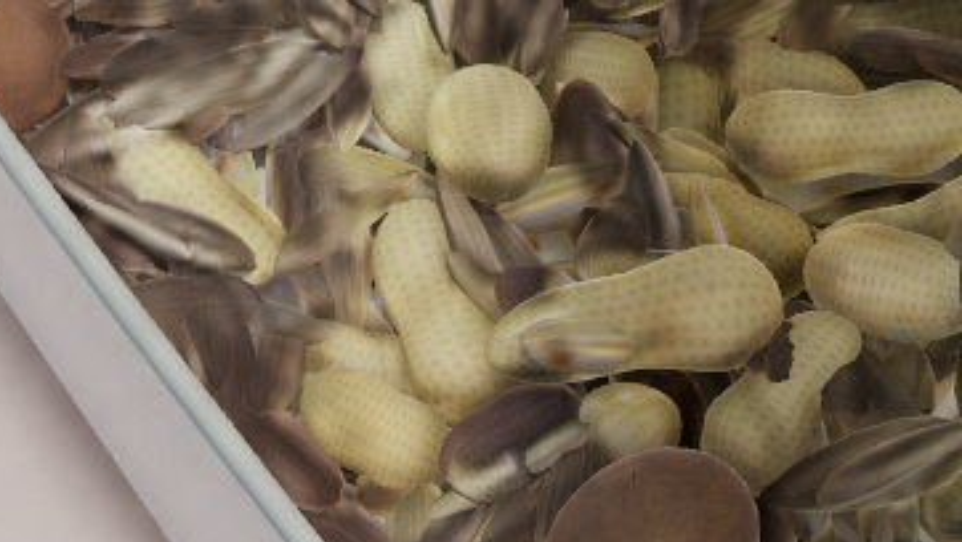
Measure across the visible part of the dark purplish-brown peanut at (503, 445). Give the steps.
True size ≈ 1.7 cm
Edge pixels: (446, 484), (579, 395)
Size in the image = √((579 - 446)² + (484 - 395)²) = 160 px
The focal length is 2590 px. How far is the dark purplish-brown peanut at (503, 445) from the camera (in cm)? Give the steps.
Distance from the camera = focal length · true size / size in the image = 2590 · 1.7 / 160 = 27.5 cm
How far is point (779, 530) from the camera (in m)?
0.28
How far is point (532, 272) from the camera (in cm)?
28.2
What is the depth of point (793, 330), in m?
0.28
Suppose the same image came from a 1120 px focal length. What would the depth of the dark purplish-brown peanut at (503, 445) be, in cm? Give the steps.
Distance from the camera = focal length · true size / size in the image = 1120 · 1.7 / 160 = 11.9 cm
